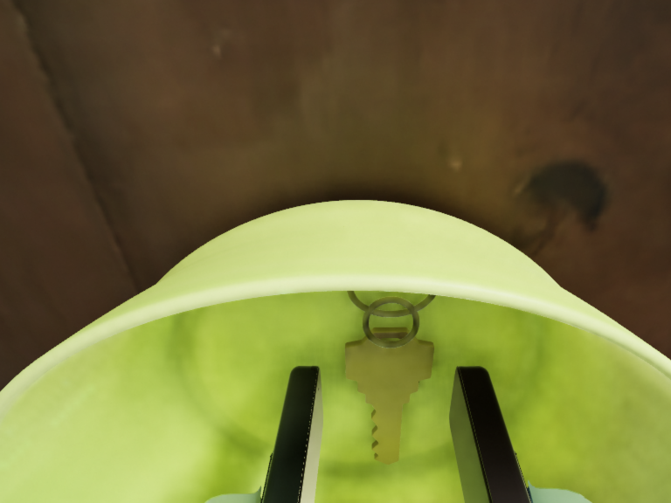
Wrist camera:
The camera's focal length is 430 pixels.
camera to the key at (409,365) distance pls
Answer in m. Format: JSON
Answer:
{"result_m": 0.106}
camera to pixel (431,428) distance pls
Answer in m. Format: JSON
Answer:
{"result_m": 0.122}
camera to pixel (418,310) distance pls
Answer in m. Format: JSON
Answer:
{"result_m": 0.097}
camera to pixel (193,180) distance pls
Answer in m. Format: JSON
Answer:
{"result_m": 0.089}
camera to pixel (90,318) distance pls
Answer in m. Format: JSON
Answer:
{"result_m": 0.110}
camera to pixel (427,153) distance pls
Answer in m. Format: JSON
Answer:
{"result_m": 0.083}
